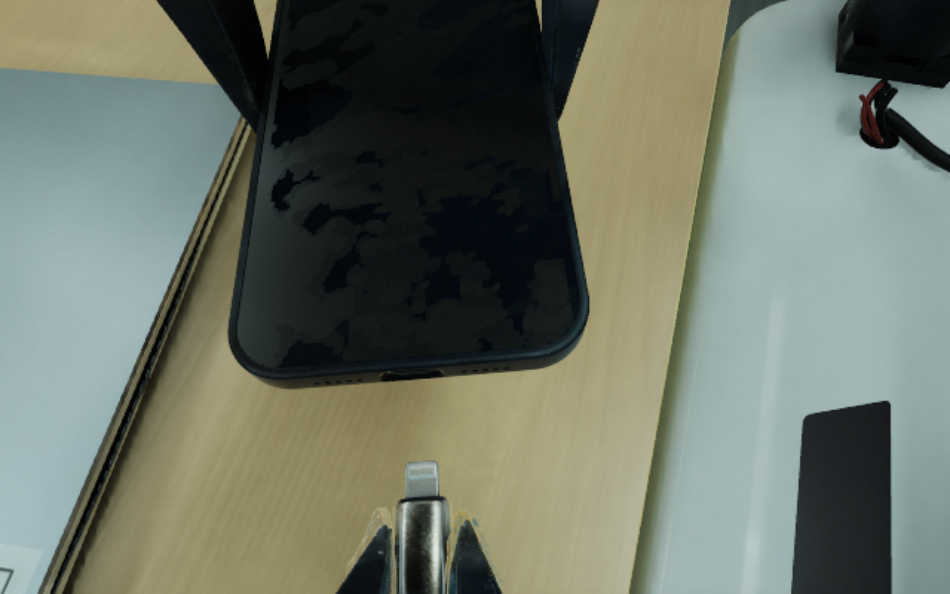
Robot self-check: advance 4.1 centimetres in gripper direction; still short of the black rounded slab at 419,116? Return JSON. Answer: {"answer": true}
